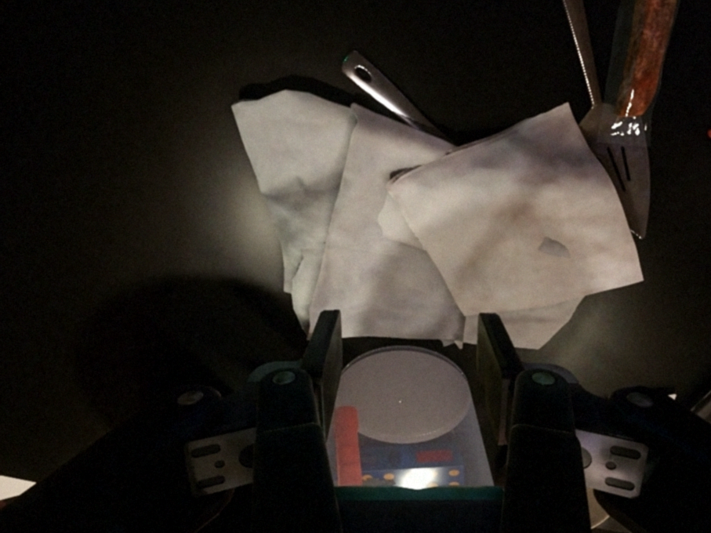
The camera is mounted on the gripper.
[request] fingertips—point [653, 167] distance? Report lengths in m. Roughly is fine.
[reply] 0.35 metres
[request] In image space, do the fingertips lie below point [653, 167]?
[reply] Yes
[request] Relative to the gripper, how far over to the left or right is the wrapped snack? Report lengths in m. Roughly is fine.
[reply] Right: 0.17 metres
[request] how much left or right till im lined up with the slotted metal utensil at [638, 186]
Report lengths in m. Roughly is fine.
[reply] Right: 0.20 metres
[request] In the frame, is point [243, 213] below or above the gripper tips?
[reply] Above
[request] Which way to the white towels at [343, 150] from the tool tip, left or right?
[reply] Left
